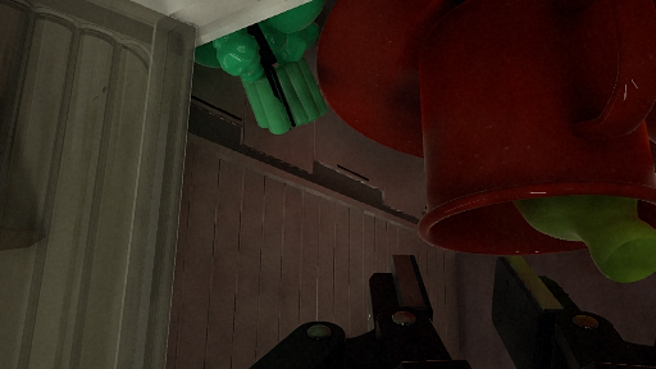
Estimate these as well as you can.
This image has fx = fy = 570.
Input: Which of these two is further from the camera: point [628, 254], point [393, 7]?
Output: point [393, 7]
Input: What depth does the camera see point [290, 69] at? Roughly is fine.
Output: around 8 inches
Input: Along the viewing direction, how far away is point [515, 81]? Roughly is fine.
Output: around 7 inches
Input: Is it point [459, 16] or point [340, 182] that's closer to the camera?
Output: point [459, 16]
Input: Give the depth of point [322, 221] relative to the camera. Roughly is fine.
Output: around 11 inches
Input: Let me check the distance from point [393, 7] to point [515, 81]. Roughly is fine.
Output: around 2 inches
